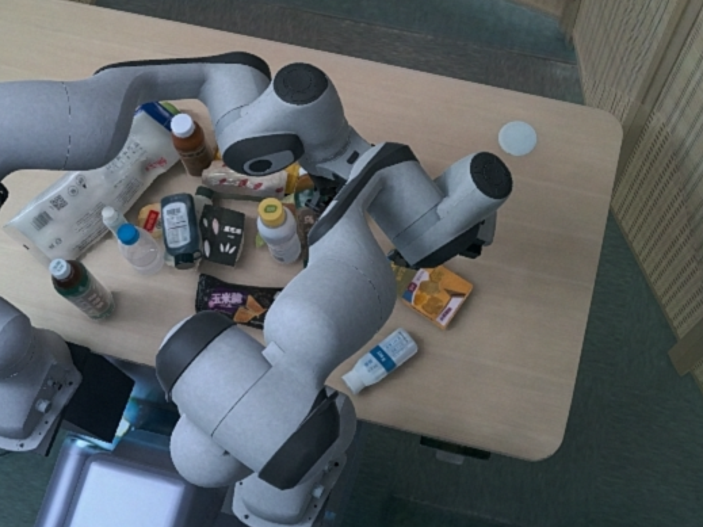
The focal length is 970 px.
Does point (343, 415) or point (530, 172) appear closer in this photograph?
point (343, 415)

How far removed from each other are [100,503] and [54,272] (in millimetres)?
401

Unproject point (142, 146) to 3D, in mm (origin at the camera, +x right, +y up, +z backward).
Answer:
(-385, 215, -1791)

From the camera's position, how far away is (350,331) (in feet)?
3.355

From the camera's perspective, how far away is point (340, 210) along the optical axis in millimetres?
1148

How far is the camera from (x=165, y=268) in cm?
181.4

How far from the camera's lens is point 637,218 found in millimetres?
2348

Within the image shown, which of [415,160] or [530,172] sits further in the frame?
[530,172]

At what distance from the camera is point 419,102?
74.59 inches

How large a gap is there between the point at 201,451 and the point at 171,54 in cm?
111.8

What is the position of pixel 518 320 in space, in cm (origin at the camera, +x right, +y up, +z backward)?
(30.0, -10.3, -173.6)

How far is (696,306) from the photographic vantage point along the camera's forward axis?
217.0 cm

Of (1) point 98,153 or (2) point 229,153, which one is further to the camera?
(2) point 229,153

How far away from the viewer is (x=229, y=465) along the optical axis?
1.071 meters

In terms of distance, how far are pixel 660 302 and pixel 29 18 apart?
5.259 feet

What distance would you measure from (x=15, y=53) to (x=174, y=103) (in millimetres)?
359

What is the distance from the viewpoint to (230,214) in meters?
1.805
